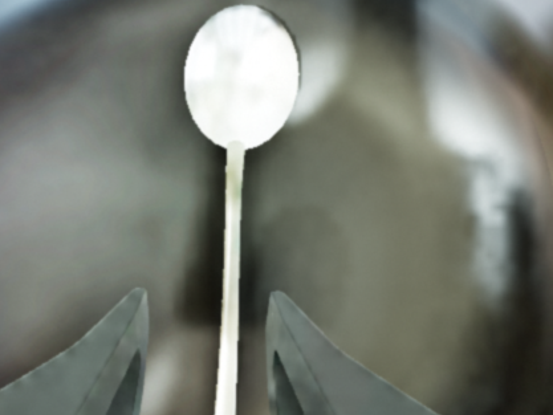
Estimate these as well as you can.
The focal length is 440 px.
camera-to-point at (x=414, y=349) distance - 0.164 metres
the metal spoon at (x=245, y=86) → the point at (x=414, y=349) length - 0.118 metres
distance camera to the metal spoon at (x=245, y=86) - 0.142 metres
